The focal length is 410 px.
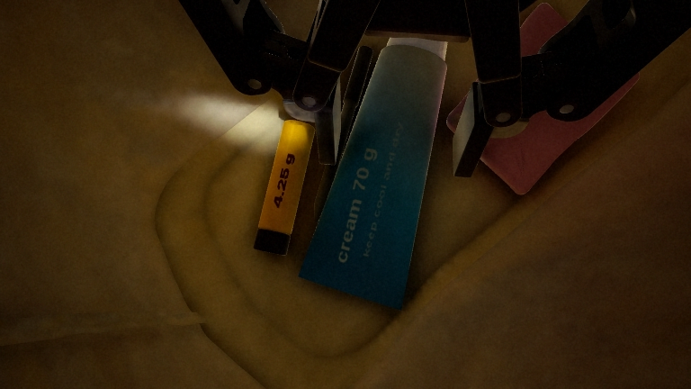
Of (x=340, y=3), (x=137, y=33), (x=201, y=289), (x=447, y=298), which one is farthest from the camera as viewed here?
(x=201, y=289)

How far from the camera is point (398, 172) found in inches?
7.01

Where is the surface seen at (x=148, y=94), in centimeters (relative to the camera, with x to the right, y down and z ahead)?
(-7.7, -3.9, 15.9)

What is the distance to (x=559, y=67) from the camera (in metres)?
0.133

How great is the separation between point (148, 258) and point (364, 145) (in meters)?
0.103

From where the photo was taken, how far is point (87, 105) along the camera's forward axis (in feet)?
0.459

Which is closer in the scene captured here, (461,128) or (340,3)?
(340,3)

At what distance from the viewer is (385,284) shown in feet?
0.599

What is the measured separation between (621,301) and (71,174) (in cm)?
16.5

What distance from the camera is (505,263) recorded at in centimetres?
15.3

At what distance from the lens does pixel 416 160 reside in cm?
17.9

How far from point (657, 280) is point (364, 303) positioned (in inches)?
4.66

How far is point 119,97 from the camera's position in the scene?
0.490 ft

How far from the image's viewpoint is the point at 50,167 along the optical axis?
127mm

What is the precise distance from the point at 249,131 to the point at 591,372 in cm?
17.2

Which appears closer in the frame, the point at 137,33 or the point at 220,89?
the point at 137,33

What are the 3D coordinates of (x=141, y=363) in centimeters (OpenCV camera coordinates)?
(-5.6, 4.6, 11.2)

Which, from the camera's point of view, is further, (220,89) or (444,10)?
(220,89)

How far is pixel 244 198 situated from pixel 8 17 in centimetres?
11.7

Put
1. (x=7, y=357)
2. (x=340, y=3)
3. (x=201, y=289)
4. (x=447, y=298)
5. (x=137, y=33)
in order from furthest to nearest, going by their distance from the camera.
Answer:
(x=201, y=289) → (x=447, y=298) → (x=137, y=33) → (x=340, y=3) → (x=7, y=357)

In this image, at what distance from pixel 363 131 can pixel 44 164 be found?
11.7 centimetres

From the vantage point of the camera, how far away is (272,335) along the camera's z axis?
189 mm

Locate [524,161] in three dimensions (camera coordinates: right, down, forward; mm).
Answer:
(82, -15, 187)
